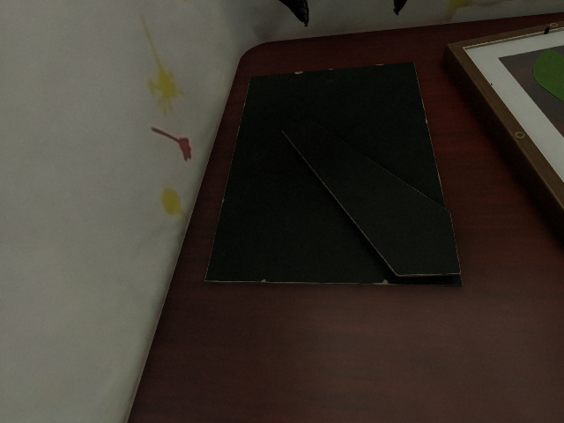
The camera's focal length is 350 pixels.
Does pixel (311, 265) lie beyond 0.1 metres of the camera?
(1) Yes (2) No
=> 1
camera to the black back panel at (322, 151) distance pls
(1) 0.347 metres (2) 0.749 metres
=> 1
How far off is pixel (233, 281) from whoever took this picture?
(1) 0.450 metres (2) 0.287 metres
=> 2
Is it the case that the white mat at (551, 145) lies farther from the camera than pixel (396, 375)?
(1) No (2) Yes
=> 2
